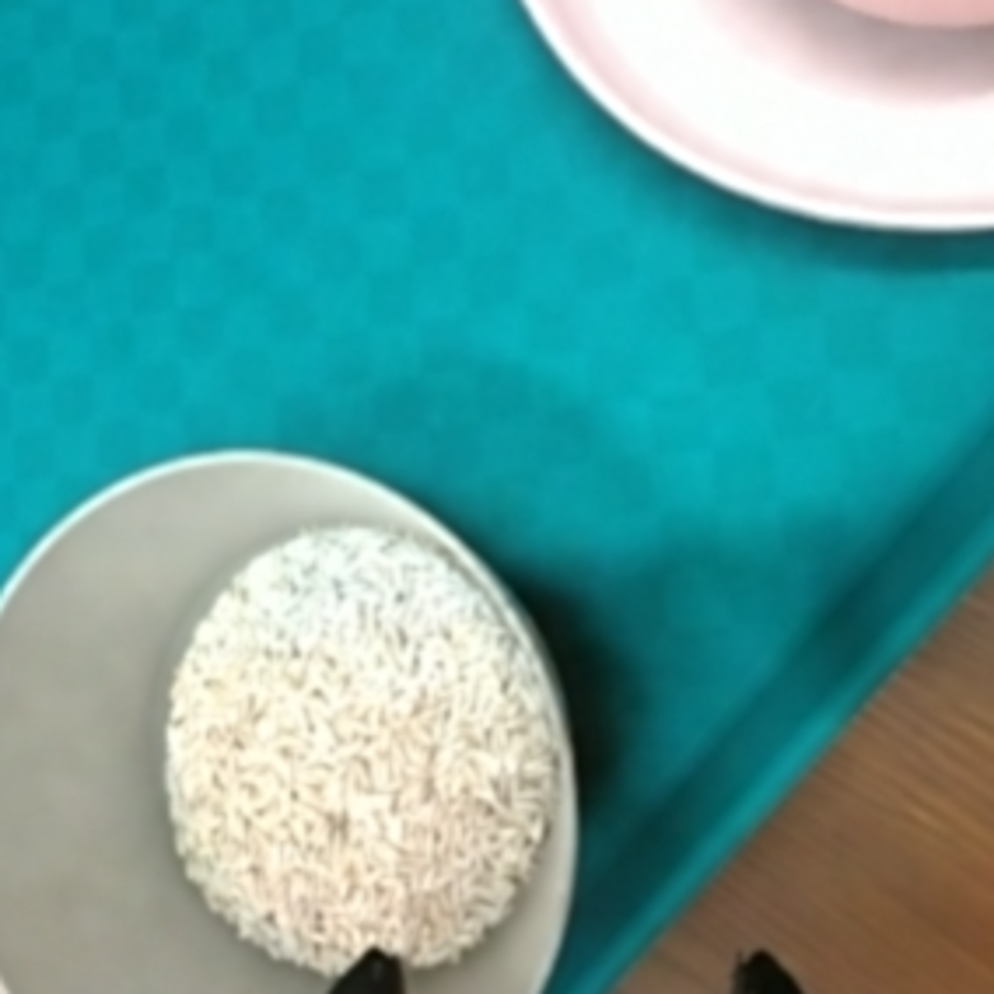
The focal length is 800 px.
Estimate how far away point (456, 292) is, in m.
0.18
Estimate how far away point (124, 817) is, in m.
0.17
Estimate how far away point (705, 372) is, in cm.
17.0
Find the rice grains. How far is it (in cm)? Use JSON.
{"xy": [341, 687], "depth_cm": 16.7}
